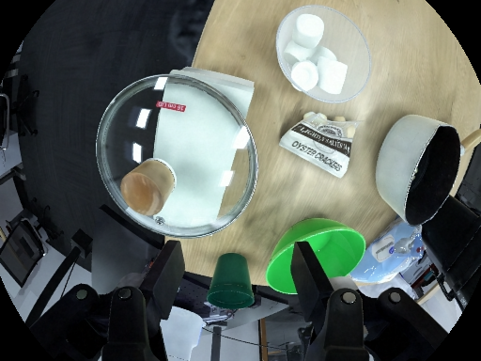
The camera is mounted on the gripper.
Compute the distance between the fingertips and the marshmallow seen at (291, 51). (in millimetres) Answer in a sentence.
I'd put it at 181 mm.
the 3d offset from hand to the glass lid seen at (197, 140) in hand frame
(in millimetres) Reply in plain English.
30 mm left, 59 mm up and 52 mm forward from the fingertips.
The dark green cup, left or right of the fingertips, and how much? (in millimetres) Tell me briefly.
Around 7 mm left.
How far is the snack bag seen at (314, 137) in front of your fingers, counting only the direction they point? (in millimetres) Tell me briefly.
Looks like 108 mm.
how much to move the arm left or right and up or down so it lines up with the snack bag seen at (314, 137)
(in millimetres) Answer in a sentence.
Move the gripper 83 mm right and 62 mm up.
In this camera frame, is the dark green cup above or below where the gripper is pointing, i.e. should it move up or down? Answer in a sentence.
That's a move down.
